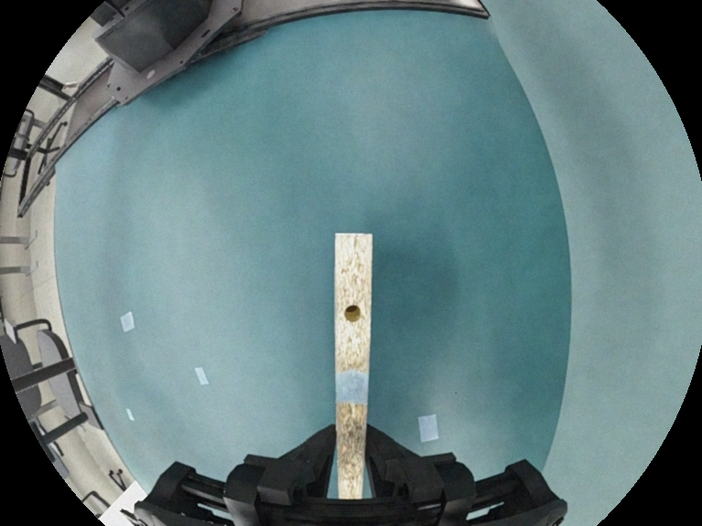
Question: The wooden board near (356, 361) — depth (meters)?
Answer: Its depth is about 0.109 m.

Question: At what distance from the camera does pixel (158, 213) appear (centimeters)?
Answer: About 18.9 cm.

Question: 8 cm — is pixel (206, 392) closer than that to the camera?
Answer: No.

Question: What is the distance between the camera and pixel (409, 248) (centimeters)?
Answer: 18.7 cm or so.

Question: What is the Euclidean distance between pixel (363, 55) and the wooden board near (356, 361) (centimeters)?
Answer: That's roughly 25.8 cm.

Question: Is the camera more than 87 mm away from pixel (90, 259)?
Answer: Yes.

